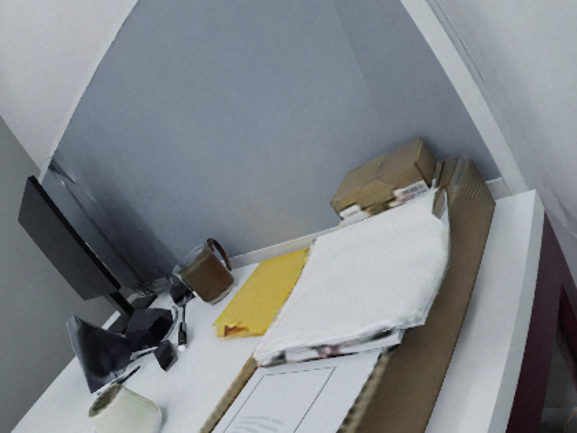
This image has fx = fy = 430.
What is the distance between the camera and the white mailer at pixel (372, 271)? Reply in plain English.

The z-distance from the camera to the white mailer at pixel (372, 271) is 39.2 cm.

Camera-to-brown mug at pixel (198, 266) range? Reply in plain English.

The brown mug at pixel (198, 266) is at a depth of 87.3 cm.

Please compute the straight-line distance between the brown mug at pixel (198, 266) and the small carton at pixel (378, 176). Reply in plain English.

A string stretched from the brown mug at pixel (198, 266) to the small carton at pixel (378, 176) would measure 49.1 cm.

